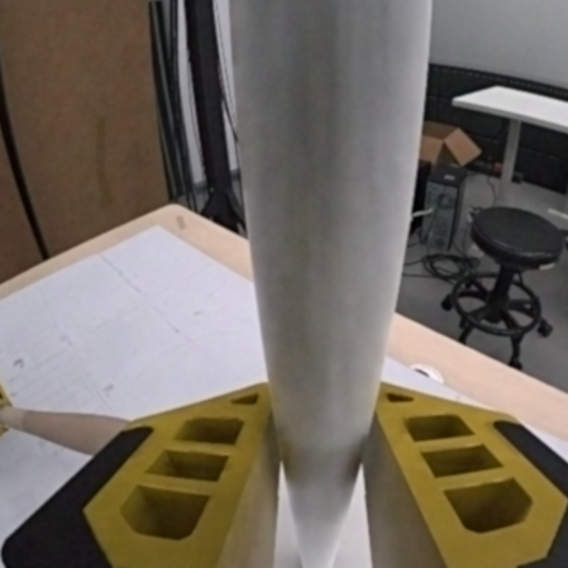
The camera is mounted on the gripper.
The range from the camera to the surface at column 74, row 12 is 1.23 meters.
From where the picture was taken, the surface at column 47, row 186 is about 1.48 meters away.
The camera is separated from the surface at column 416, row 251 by 1.77 meters.
